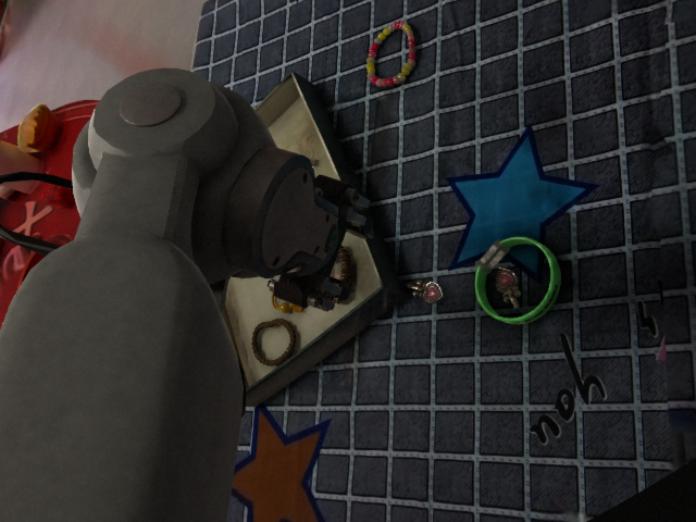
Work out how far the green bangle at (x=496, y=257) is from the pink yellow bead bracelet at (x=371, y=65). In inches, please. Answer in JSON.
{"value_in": 10.5}
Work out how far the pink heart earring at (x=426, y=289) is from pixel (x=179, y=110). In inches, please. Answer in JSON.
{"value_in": 15.5}
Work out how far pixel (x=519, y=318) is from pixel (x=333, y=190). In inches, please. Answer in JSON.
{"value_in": 7.3}
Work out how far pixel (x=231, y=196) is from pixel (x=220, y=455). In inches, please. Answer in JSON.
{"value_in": 4.2}
